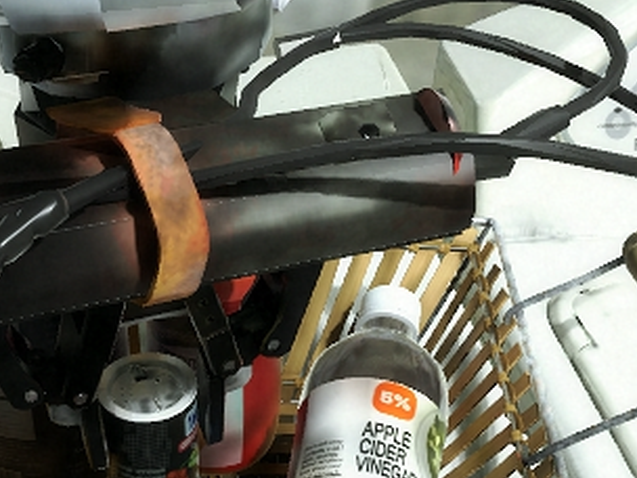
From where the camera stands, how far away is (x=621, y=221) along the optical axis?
76.4 centimetres

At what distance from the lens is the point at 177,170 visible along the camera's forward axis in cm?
28.4

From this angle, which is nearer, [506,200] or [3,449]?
[3,449]

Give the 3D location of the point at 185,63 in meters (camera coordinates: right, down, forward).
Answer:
(-0.037, -0.049, 0.326)

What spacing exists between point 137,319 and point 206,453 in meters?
0.153

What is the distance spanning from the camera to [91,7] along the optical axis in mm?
223

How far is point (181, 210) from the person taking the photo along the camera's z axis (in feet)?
0.925

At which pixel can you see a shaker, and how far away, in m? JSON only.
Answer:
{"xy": [164, 401], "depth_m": 0.450}

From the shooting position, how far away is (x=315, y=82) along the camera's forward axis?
763 millimetres

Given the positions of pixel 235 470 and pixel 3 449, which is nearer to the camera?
pixel 3 449

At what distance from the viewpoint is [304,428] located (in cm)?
51.6

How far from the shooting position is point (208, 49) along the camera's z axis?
0.327 m

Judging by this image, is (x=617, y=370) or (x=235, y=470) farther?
(x=617, y=370)

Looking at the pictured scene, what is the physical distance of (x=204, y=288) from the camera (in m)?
0.408

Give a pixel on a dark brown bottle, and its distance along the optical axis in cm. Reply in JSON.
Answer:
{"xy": [363, 435], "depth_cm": 49.7}

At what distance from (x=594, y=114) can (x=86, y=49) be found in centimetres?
49.1

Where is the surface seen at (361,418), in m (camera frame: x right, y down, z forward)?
(0.019, 0.078, 0.504)

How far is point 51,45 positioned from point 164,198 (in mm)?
68

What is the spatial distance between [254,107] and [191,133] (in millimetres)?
34
